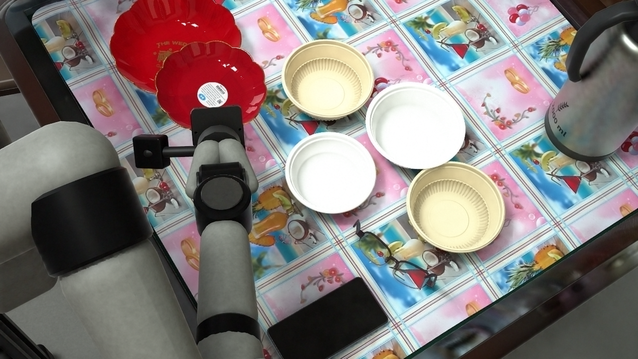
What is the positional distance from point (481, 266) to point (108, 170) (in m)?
0.694

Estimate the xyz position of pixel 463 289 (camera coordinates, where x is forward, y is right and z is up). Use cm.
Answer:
(113.3, 21.0, -16.1)

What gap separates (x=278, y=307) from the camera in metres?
1.102

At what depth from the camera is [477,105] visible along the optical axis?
50.25 inches

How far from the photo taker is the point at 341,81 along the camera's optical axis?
4.191ft

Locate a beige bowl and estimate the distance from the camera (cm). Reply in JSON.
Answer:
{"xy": [321, 66], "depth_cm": 128.4}

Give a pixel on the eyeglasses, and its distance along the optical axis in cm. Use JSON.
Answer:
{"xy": [376, 244], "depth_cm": 115.1}

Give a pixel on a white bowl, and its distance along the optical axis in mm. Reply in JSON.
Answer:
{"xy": [415, 141], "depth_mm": 1236}

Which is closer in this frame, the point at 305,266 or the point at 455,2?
the point at 305,266

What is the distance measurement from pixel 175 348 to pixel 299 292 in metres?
0.507

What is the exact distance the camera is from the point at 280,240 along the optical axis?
1.148 metres

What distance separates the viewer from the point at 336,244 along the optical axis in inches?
45.31

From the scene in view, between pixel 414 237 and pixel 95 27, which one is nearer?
pixel 414 237

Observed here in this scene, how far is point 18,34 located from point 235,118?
0.485 metres

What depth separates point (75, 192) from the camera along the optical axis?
584 mm

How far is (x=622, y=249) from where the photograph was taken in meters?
1.175

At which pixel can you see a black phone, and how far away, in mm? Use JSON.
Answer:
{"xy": [348, 301], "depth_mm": 1102}

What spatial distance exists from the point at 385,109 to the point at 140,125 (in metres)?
0.384

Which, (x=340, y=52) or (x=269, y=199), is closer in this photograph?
(x=269, y=199)

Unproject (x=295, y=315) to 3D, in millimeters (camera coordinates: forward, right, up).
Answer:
(1087, -33, -191)

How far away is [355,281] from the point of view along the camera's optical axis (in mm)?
1116
